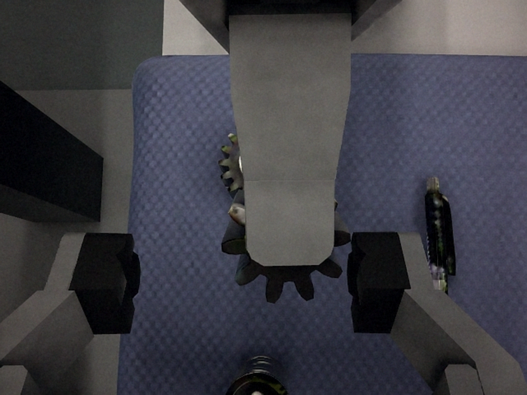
end effector tip to the point at (310, 350) distance (cm)	19.4
the point at (192, 369) approach-axis distance ahead of gripper (cm)	6.1
sideways alignment to the point at (350, 156) (cm; count right as positive)	5.7
forward reach from the jaw tips to the point at (350, 156) (cm)	16.1
end effector lateral offset to the point at (192, 369) (cm; positive means right)	-3.5
